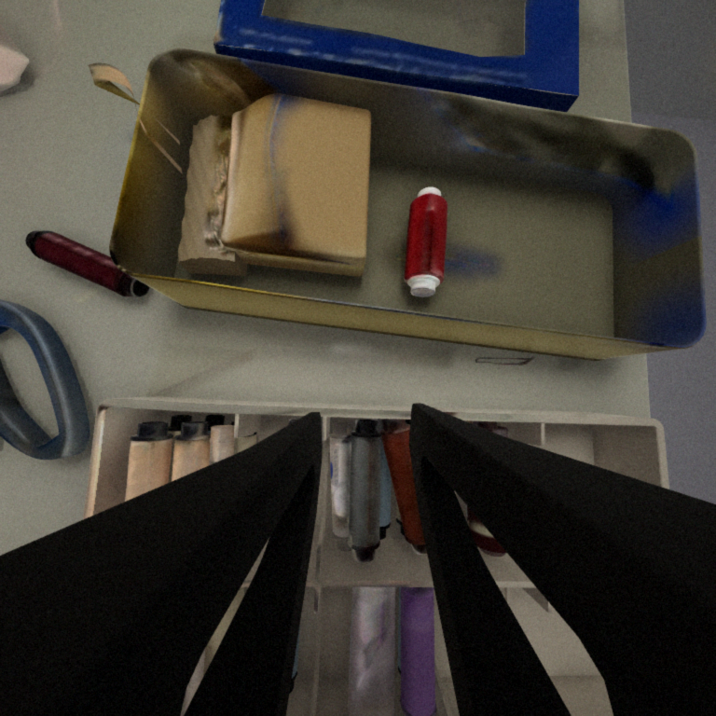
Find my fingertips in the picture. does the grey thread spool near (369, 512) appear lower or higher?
lower
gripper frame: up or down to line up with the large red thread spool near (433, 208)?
up
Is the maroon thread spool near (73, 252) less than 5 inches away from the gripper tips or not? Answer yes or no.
no
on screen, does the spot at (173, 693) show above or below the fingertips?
below
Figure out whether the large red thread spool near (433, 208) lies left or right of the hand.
right
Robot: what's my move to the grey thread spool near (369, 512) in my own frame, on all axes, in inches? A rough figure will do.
right by 0 inches, down by 2 inches and forward by 1 inch
